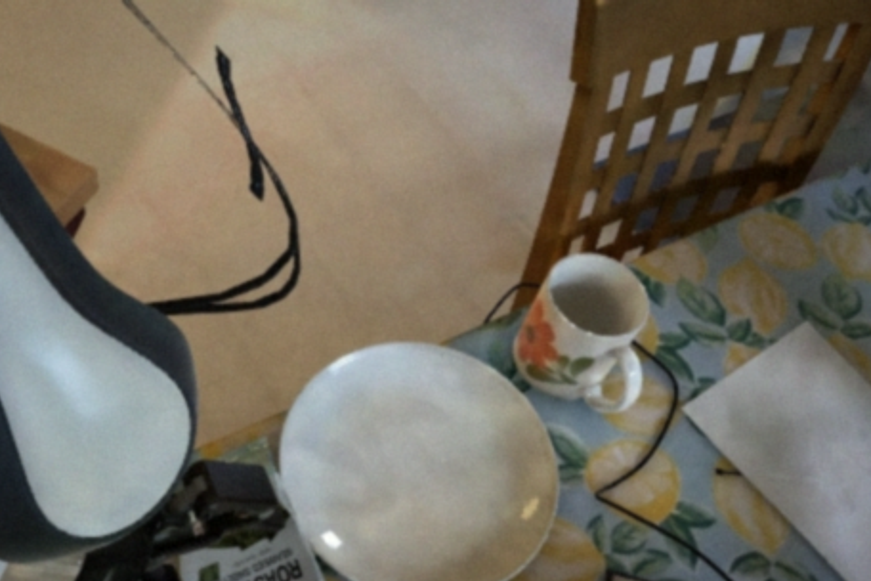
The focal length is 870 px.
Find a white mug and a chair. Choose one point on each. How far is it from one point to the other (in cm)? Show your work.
White mug: pixel (594, 325), depth ≈ 76.7 cm
Chair: pixel (616, 46), depth ≈ 78.6 cm
Difference across the image ≈ 25.3 cm
Depth difference = 78.6 - 76.7 = 1.9 cm
Total distance = sqrt(difference across the image^2 + depth difference^2) = sqrt(25.3^2 + 1.9^2) = 25.4 cm
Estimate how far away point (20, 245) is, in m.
0.251
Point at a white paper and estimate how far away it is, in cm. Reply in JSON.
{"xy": [787, 392], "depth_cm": 77.9}
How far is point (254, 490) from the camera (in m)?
0.507
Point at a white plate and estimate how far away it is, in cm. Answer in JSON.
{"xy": [480, 482], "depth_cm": 69.1}
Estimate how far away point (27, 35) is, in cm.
204.4
